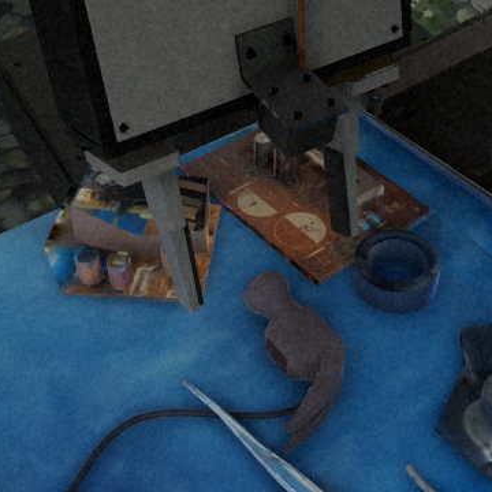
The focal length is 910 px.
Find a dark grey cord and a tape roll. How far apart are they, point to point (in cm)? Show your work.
Dark grey cord: at (79, 476), depth ≈ 45.4 cm
Tape roll: at (398, 299), depth ≈ 52.1 cm
Difference in the image plane ≈ 19.1 cm
Depth difference = 52.1 − 45.4 = 6.7 cm
Straight-line distance = √(difference in the image plane² + depth difference²) = √(19.1² + 6.7²) = 20.2 cm
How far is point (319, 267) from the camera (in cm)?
55.2
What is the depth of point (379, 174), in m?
0.61
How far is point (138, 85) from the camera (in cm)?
33.9
